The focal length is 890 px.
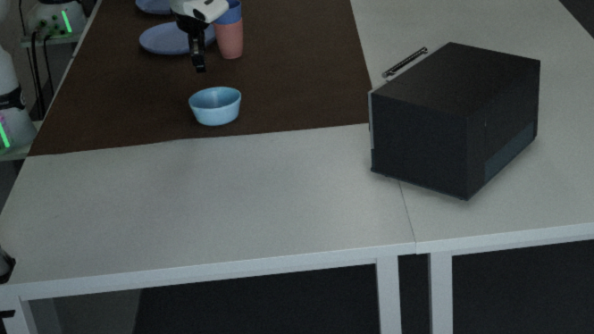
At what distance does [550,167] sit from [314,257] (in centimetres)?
53.1

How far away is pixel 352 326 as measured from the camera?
254.0 cm

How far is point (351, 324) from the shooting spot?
8.358ft

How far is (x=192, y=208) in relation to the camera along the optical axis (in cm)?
174.7

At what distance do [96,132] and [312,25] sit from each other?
0.775 metres

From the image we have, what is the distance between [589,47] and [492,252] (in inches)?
31.31

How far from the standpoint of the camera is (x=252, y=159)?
6.226 feet

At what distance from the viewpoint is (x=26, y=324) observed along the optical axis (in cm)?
166.5

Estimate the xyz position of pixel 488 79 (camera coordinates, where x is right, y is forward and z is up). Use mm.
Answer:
(368, 1691, 170)

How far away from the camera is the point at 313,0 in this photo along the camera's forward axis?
2.759 m

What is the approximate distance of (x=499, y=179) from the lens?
5.670ft

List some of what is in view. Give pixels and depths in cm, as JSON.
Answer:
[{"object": "black box", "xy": [454, 97], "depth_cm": 163.3}, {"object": "pink cup", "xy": [230, 37], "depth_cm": 235.4}, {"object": "light blue bowl", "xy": [220, 101], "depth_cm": 212.2}]

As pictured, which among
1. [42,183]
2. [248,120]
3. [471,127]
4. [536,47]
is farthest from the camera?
[536,47]

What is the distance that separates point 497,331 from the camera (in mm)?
2453

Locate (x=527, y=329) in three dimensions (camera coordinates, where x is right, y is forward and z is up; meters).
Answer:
(0.643, 2.446, -0.455)

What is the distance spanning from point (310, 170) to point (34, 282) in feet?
1.896

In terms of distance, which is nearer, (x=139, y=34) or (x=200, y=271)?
(x=200, y=271)

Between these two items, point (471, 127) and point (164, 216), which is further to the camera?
point (164, 216)
